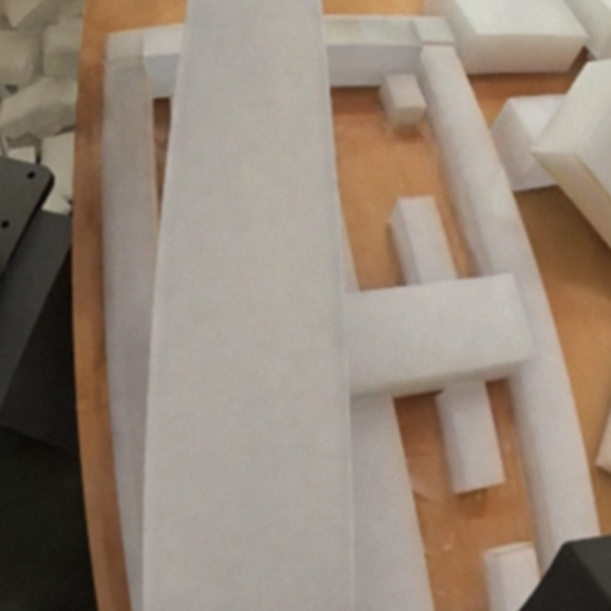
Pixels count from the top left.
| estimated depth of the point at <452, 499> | 30.5 cm |
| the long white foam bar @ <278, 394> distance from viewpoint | 13.9 cm |
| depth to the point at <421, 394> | 32.6 cm |
